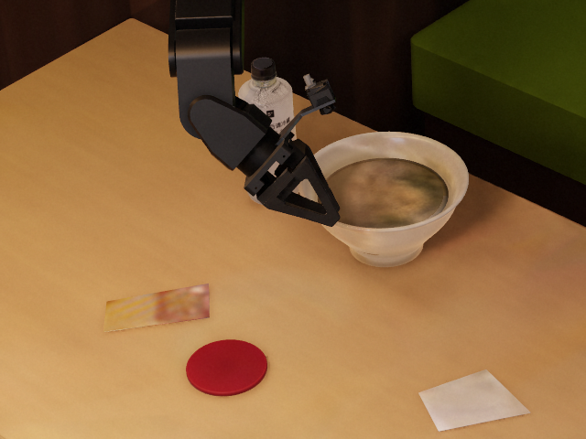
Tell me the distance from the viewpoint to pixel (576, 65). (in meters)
3.10 m
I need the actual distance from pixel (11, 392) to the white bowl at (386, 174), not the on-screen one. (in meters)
0.51 m
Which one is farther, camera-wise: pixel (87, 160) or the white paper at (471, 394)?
pixel (87, 160)
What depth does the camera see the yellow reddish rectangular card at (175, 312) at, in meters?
2.20 m
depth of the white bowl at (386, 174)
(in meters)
2.26 m
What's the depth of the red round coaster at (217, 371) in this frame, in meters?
2.11 m
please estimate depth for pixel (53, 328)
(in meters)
2.19 m
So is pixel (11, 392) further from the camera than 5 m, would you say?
no
